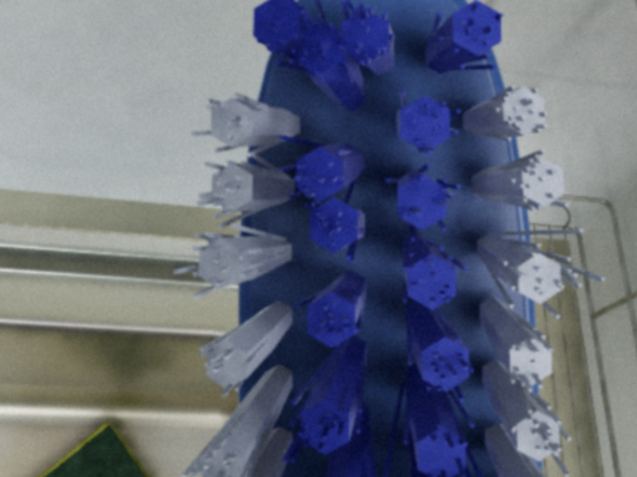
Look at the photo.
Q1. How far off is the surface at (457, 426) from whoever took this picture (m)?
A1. about 0.080 metres

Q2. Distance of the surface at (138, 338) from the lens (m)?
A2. about 0.455 metres

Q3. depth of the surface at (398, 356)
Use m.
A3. about 0.100 metres

